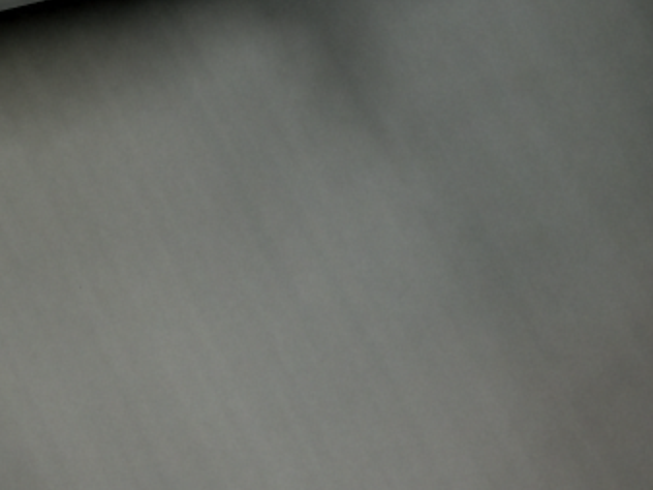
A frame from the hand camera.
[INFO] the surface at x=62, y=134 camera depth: 10.0 in.
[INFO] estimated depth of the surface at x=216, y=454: 10.1 in.
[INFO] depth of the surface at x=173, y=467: 10.1 in.
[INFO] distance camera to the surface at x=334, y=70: 10.1 in.
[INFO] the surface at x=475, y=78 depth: 10.2 in.
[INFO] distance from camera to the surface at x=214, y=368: 10.1 in.
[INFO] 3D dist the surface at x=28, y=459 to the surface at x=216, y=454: 2.7 in.
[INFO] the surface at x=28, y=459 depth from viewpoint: 10.1 in.
